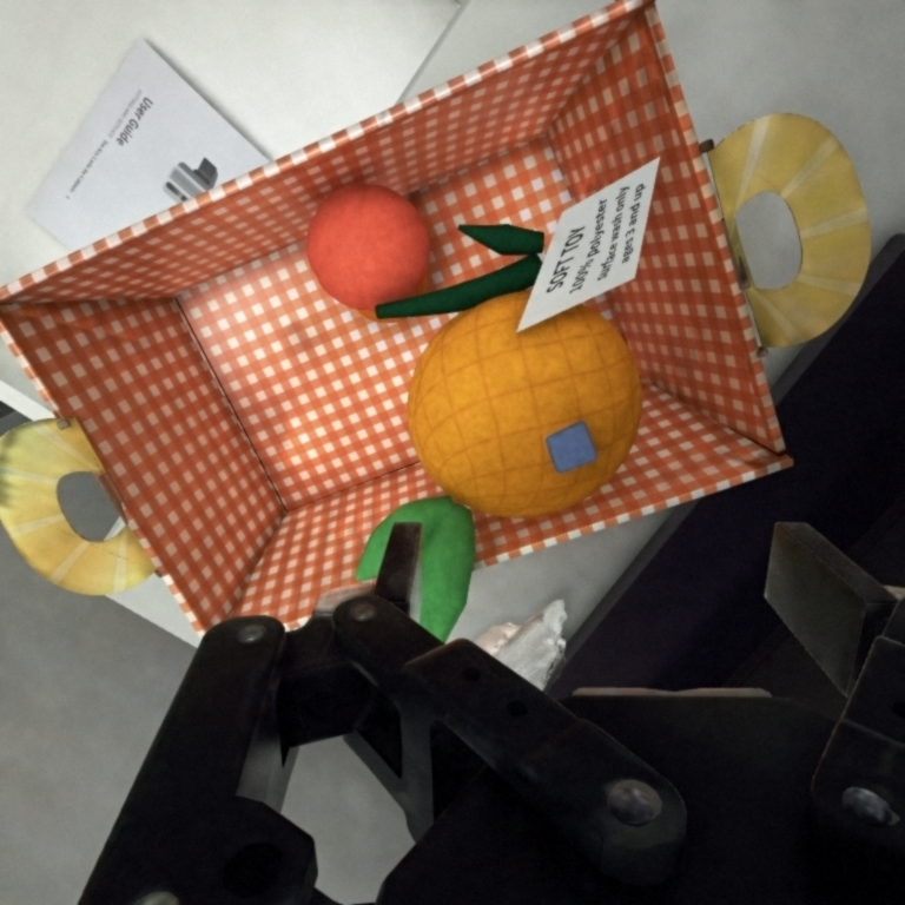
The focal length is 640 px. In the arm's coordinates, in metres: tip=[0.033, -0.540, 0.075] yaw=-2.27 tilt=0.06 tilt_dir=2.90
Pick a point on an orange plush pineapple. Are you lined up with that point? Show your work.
Orange plush pineapple: at (486, 423)
Where the gripper would land: (547, 446)
Gap right in the image ≈ -0.023 m
Gap up in the image ≈ 0.008 m
Image right, in the arm's axes = (cos(yaw), sin(yaw)) = (cos(-2.27), sin(-2.27)) = (-0.644, -0.765)
Image up, in the arm's axes = (-sin(yaw), cos(yaw)) = (0.765, -0.644)
Move = gap right × image right + gap up × image up = -0.023 × (-0.644, -0.765) + 0.008 × (0.765, -0.644) = (0.021, 0.012) m
New position = tip + move = (0.033, -0.540) + (0.021, 0.012) = (0.054, -0.528) m
Length of the move = √(0.021² + 0.012²) = 0.024 m
Lined up (within 0.02 m)? 0.024 ≥ 0.02, so no
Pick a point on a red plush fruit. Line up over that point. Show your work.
Red plush fruit: at (370, 242)
Where the gripper would land: (547, 446)
Gap right in the image ≈ -0.066 m
Gap up in the image ≈ 0.069 m
Image right, in the arm's axes = (cos(yaw), sin(yaw)) = (cos(-2.27), sin(-2.27)) = (-0.644, -0.765)
Image up, in the arm's axes = (-sin(yaw), cos(yaw)) = (0.765, -0.644)
Move = gap right × image right + gap up × image up = -0.066 × (-0.644, -0.765) + 0.069 × (0.765, -0.644) = (0.095, 0.006) m
New position = tip + move = (0.033, -0.540) + (0.095, 0.006) = (0.128, -0.534) m
Length of the move = √(0.095² + 0.006²) = 0.095 m
Lined up before moving (within 0.02 m)? 0.095 ≥ 0.02, so no
